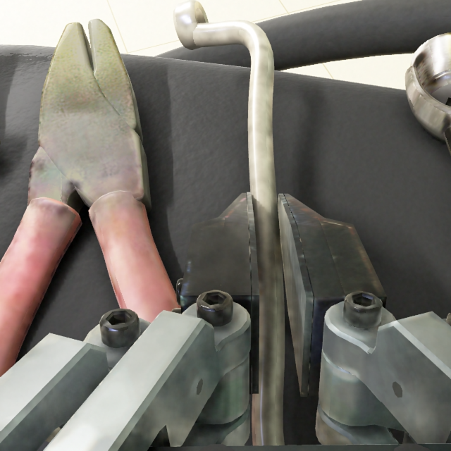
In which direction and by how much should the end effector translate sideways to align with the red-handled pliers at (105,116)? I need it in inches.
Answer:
1.9 inches to the left
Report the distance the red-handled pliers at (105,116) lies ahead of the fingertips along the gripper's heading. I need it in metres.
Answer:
0.032 metres
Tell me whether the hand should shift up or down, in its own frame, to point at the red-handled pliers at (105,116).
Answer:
up
